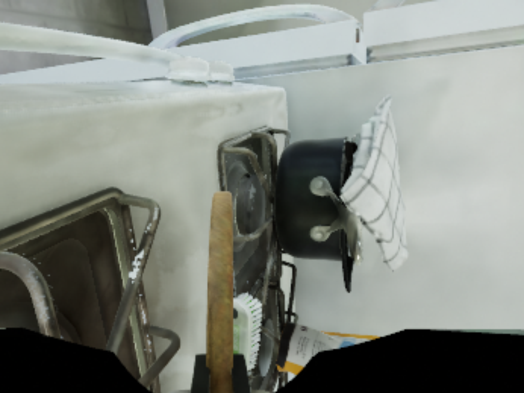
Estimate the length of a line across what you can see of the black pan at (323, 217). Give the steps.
True size ≈ 15.5 cm
Edges: (318, 138), (318, 259)
Size in the image = 259 - 138 = 121 px
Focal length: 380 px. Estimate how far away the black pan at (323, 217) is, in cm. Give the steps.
Depth = focal length × true size / size in the image = 380 × 15.5 / 121 = 48.7 cm
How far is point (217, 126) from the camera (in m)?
0.41
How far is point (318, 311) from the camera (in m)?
0.78
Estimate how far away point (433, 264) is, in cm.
66.8
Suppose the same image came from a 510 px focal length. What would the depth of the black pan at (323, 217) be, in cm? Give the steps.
Depth = focal length × true size / size in the image = 510 × 15.5 / 121 = 65.3 cm
